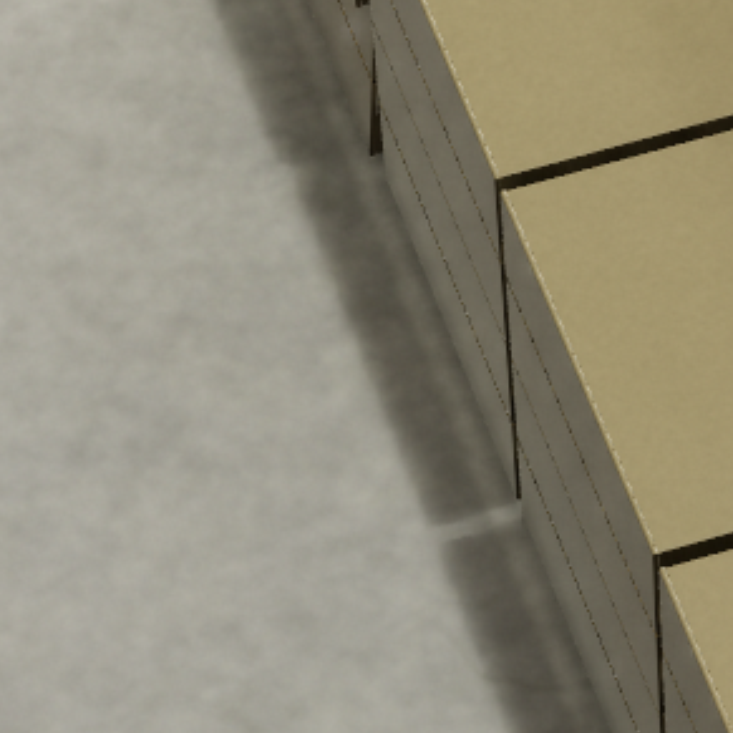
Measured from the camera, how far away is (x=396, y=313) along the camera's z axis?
2.540 m

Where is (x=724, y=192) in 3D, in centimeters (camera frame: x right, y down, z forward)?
(13.1, -6.4, 231.5)

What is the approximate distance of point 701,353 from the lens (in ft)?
7.440

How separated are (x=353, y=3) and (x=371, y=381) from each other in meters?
0.156

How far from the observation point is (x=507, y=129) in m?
2.340

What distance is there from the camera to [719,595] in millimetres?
2200

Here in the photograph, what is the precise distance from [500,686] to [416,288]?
20.1 cm

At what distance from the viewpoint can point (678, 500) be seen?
2.227 m

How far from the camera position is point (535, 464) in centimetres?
240.9

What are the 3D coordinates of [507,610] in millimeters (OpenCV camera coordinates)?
(54, 94, 2443)

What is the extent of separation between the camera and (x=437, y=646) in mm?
2435

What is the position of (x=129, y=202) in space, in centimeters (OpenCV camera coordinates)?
(-9.7, -6.7, 258.5)

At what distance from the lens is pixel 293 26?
264.1 centimetres

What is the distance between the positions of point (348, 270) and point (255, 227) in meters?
0.045

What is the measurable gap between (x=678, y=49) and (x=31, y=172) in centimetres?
35.1

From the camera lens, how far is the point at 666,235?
2.303 m
